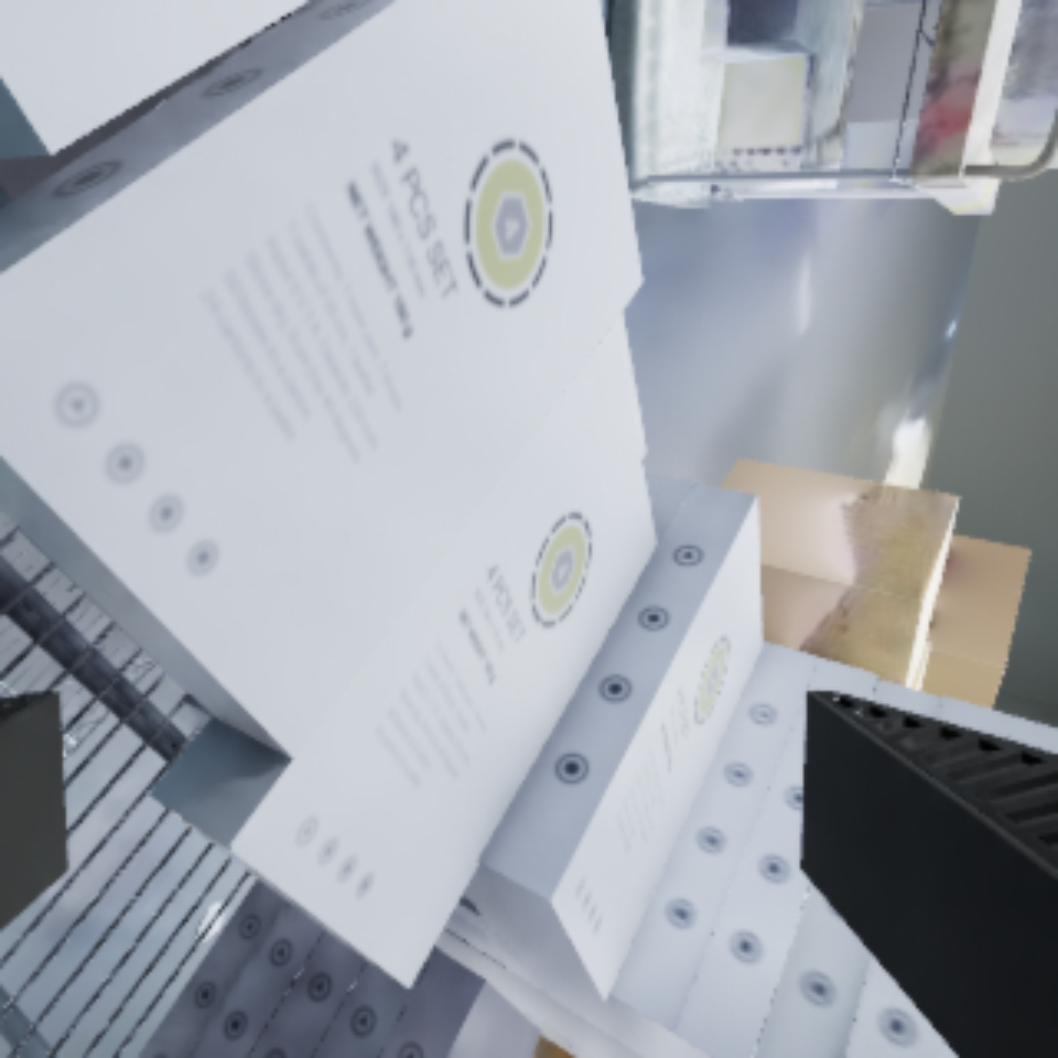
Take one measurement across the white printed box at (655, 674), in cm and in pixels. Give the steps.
Real span ≈ 20.2 cm
Endpoints: (534, 948), (737, 491)
Span in pixels = √((737 - 534)² + (948 - 491)²) = 500 px
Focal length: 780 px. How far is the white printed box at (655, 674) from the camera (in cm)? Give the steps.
Depth = focal length × real span / span in pixels = 780 × 20.2 / 500 = 31.5 cm
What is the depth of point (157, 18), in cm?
11.5
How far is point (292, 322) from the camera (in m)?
0.149
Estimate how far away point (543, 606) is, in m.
0.261
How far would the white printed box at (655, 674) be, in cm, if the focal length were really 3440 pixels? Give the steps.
Depth = focal length × real span / span in pixels = 3440 × 20.2 / 500 = 139.0 cm
